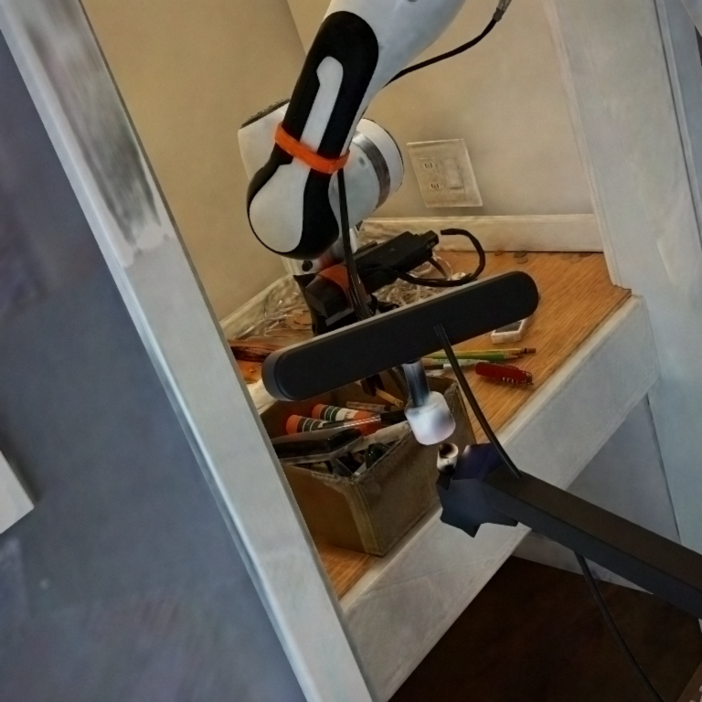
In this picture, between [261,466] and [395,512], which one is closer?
[261,466]

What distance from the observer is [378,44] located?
2.774 feet

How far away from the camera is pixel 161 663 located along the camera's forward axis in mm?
777

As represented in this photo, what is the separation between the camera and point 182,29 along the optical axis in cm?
162.2

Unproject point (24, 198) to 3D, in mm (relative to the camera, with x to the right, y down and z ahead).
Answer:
(-213, -99, 665)

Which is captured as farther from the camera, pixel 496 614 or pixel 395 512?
pixel 496 614

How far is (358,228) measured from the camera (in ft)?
3.847

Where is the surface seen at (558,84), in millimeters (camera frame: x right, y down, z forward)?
(308, -394, 1512)

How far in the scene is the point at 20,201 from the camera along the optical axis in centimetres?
66.3

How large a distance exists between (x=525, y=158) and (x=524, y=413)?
0.515m

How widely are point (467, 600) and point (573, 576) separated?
930 millimetres

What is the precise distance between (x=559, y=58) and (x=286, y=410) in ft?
1.927

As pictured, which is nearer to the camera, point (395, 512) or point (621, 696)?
point (395, 512)

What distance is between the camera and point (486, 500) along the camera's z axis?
0.615 m

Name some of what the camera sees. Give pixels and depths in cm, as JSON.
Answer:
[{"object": "red pocketknife", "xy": [520, 377], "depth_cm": 132.0}]

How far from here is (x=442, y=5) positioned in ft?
2.763

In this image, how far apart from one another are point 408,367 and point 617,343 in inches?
34.79

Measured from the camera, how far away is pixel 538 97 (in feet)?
5.073
